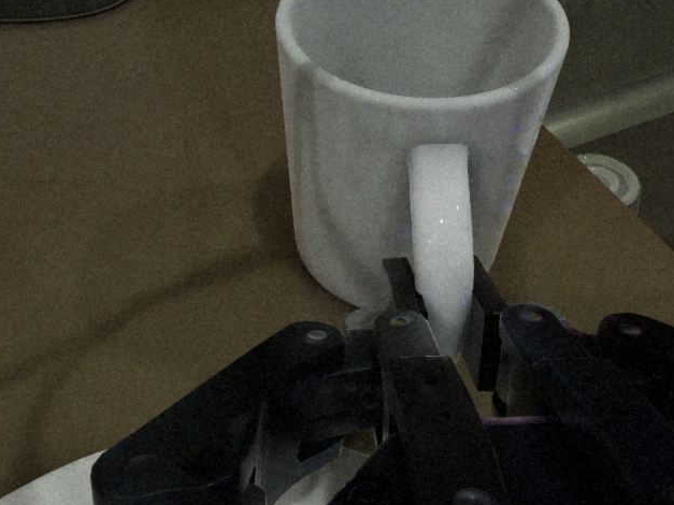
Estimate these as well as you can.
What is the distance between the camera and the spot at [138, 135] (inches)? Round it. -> The depth at the spot at [138, 135] is 11 inches.
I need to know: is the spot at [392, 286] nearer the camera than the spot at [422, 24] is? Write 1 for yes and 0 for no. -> 1
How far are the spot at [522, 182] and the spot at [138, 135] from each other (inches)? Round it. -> A string stretched from the spot at [522, 182] to the spot at [138, 135] would measure 7 inches.
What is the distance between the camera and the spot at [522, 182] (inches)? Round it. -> Looking through the camera, the spot at [522, 182] is about 10 inches away.
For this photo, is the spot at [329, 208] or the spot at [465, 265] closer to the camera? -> Between the spot at [329, 208] and the spot at [465, 265], the lens is nearest to the spot at [465, 265].
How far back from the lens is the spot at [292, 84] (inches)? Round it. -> The spot at [292, 84] appears at a camera distance of 6 inches.
